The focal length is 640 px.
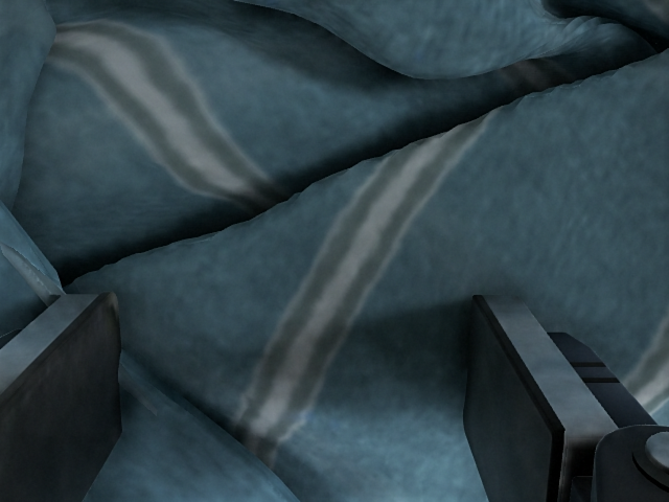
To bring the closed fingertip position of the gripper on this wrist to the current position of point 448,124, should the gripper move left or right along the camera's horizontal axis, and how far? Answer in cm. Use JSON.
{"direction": "right", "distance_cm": 2.3}

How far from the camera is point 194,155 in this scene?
0.299 ft

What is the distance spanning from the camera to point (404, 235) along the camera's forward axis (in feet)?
0.281

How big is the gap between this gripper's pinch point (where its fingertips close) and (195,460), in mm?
22

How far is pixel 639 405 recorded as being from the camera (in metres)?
0.066

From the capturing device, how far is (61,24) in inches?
3.45

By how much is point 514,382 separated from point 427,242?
25 mm

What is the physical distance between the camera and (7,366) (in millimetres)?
67

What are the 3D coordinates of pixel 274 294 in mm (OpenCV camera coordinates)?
(-8, 6, 88)

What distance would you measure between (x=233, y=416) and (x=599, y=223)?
6.0 centimetres

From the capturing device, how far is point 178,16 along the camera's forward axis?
0.088 m

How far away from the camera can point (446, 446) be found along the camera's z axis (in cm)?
10.2

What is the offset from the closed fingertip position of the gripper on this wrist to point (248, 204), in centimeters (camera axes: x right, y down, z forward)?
(-0.7, -2.2, 0.1)

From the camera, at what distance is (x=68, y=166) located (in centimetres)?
9.2

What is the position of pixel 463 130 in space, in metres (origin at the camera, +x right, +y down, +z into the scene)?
(0.017, -0.016, 0.084)

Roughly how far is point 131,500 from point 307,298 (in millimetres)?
43

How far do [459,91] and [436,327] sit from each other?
0.034 metres

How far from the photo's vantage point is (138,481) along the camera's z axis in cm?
9.7

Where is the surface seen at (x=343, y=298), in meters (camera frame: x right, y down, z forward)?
(0.001, 0.007, 0.088)

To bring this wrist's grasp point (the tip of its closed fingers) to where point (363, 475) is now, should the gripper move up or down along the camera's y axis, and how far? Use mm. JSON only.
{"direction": "down", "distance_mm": 22}

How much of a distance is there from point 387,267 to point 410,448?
0.033 meters
